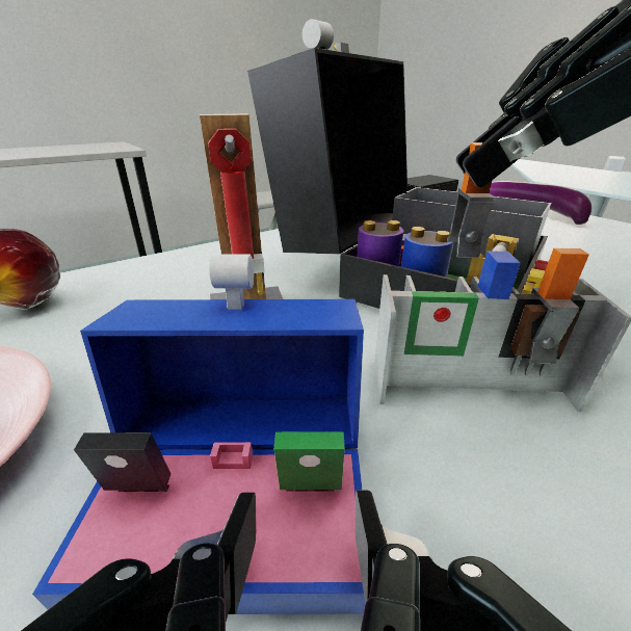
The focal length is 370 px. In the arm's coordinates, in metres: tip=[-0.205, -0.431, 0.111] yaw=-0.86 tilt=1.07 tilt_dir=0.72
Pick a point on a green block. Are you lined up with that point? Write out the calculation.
Green block: pixel (316, 472)
Where the gripper would land if lowered straight down: (307, 540)
Offset right in the image ≈ 0.004 m
Offset up in the image ≈ 0.019 m
Image right, in the arm's axes = (cos(yaw), sin(yaw)) = (cos(-0.86), sin(-0.86)) = (0.652, -0.758)
Image up, in the arm's axes = (-sin(yaw), cos(yaw)) = (0.758, 0.652)
Move = offset right × image right + offset up × image up = 0.004 × (0.652, -0.758) + 0.019 × (0.758, 0.652) = (0.017, 0.009) m
Goal = tip + move = (-0.205, -0.431) + (0.017, 0.009) = (-0.188, -0.422) m
Length of the move = √(0.017² + 0.009²) = 0.019 m
Lined up (within 0.02 m)? 0.019 < 0.02, so yes
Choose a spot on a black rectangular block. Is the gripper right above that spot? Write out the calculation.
Black rectangular block: pixel (110, 453)
Where the gripper would land if lowered straight down: (307, 540)
Offset right in the image ≈ -0.084 m
Offset up in the image ≈ 0.017 m
Image right, in the arm's axes = (cos(yaw), sin(yaw)) = (cos(-0.86), sin(-0.86)) = (0.652, -0.758)
Image up, in the arm's axes = (-sin(yaw), cos(yaw)) = (0.758, 0.652)
Move = offset right × image right + offset up × image up = -0.084 × (0.652, -0.758) + 0.017 × (0.758, 0.652) = (-0.042, 0.075) m
Goal = tip + move = (-0.205, -0.431) + (-0.042, 0.075) = (-0.247, -0.356) m
Length of the move = √((-0.042)² + 0.075²) = 0.086 m
Lined up (within 0.02 m)? 0.086 ≥ 0.02, so no
